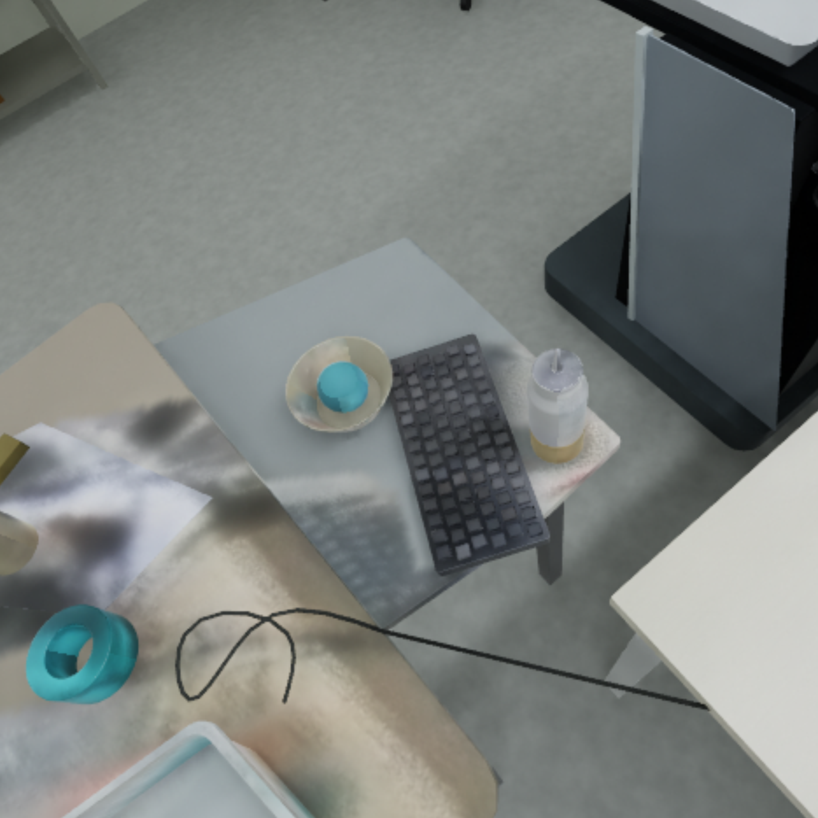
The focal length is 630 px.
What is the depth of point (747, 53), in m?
0.855
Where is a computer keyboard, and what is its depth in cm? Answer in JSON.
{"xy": [463, 491], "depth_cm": 71.2}
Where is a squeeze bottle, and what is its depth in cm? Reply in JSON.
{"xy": [550, 391], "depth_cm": 60.1}
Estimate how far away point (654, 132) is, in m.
1.015
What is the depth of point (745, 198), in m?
0.949
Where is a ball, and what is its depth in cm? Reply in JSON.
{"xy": [347, 393], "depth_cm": 76.2}
